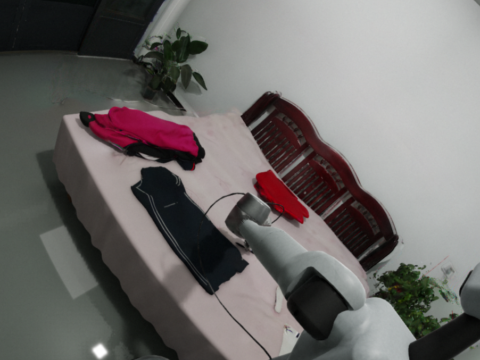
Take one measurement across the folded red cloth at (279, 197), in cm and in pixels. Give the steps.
Actual span ≈ 45.3 cm
Endpoints: (257, 173), (303, 223)
Apparent span = √((303 - 257)² + (223 - 173)²) = 68 px
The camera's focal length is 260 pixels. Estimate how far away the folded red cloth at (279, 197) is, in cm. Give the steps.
Distance from the camera = focal length · actual span / apparent span = 260 · 45.3 / 68 = 173.2 cm
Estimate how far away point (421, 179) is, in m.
1.826
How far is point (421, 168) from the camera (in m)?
1.805
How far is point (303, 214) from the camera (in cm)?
179.4
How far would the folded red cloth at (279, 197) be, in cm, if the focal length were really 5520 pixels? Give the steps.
Distance from the camera = focal length · actual span / apparent span = 5520 · 45.3 / 68 = 3677.3 cm
